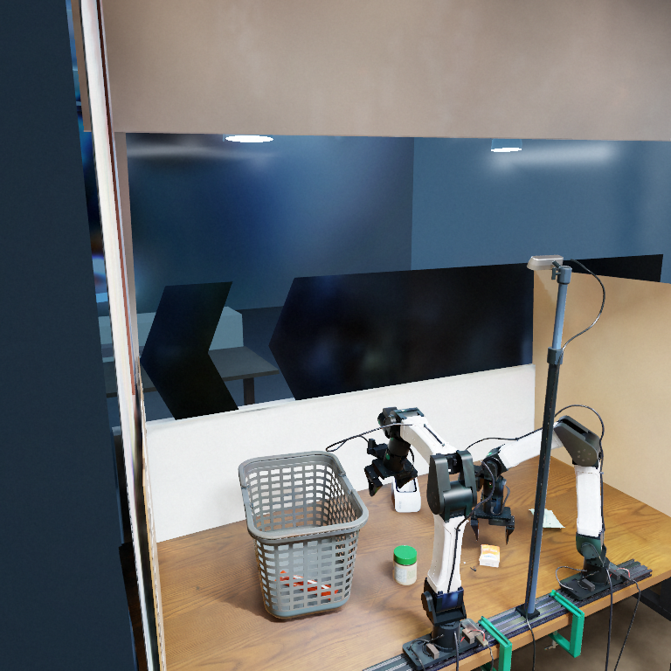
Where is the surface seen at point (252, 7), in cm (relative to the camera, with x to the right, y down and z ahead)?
(-23.6, -92.8, 153.2)

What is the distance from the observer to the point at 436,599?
1211 millimetres

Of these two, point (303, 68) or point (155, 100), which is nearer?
point (155, 100)

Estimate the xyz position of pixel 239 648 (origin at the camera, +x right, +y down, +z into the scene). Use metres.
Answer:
(-0.228, 0.745, 1.289)

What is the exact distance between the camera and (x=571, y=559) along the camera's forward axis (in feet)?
5.291

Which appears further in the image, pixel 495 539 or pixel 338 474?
pixel 495 539

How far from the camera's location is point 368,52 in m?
1.722

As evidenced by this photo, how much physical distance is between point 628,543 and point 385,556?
0.764 meters

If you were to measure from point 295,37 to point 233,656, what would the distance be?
5.492 ft

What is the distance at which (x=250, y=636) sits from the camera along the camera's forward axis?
1.326m

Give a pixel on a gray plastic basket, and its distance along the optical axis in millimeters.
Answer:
(321,560), 1325 millimeters

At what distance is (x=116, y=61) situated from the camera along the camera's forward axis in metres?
1.402

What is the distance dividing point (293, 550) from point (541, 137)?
178.6 cm

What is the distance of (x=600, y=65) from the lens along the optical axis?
220.4 centimetres

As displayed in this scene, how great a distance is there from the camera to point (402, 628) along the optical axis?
4.423 ft

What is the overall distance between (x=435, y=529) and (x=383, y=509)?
705 millimetres

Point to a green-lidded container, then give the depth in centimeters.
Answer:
(407, 577), 149.2 centimeters

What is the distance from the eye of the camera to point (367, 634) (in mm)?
1329

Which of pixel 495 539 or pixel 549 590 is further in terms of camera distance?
pixel 495 539
